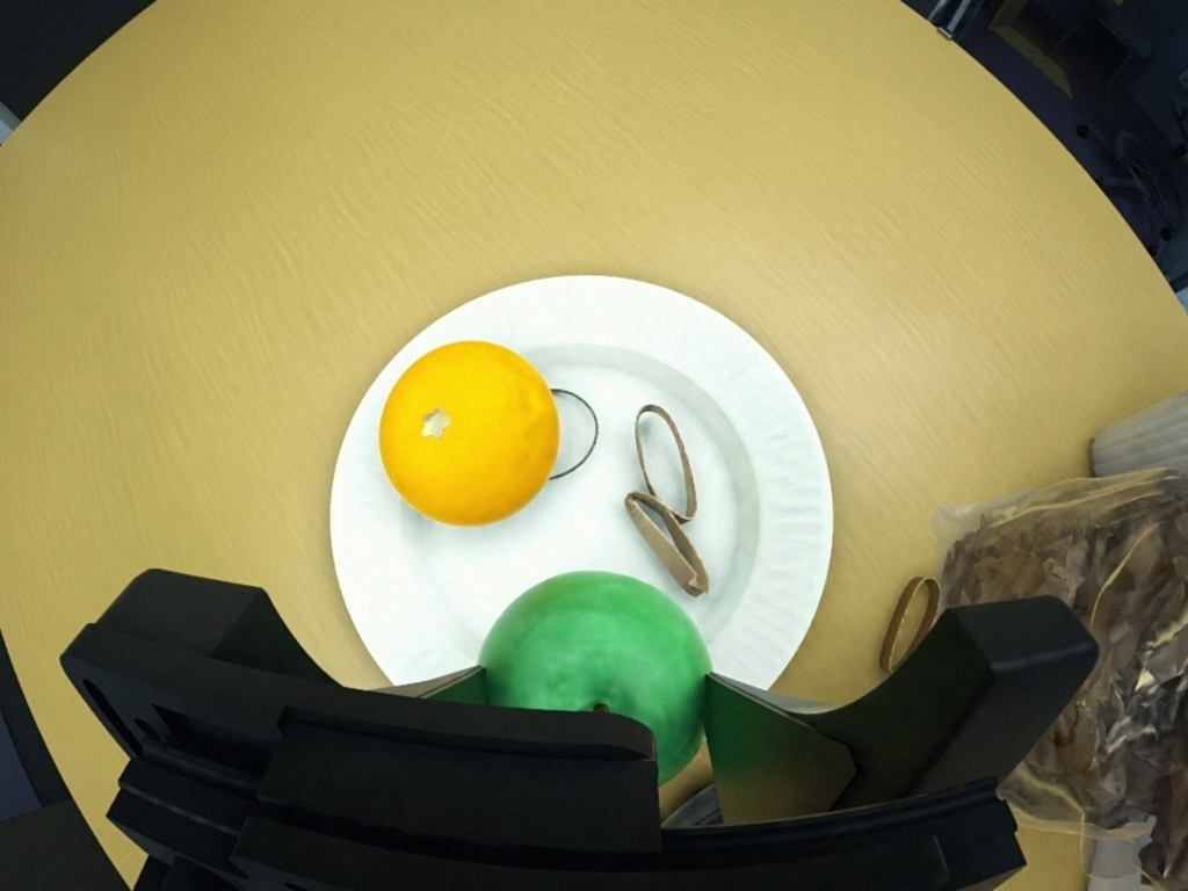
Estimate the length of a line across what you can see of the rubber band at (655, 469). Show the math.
Real size ≈ 7.8 cm
Edges: (645, 405), (672, 576)
Size in pixels = √((672 - 645)² + (576 - 405)²) = 173 px
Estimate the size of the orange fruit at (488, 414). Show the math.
Real size ≈ 7.2 cm
Edges: (404, 499), (535, 369)
Size in pixels = √((535 - 404)² + (499 - 369)²) = 185 px
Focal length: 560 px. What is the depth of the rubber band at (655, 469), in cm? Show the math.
Distance from the camera = focal length · real size / size in pixels = 560 · 7.8 / 173 = 25.2 cm
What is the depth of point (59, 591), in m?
0.239
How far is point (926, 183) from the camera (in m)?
0.299
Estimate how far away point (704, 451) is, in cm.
25.9
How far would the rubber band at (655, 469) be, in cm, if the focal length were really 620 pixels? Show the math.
Distance from the camera = focal length · real size / size in pixels = 620 · 7.8 / 173 = 28.0 cm
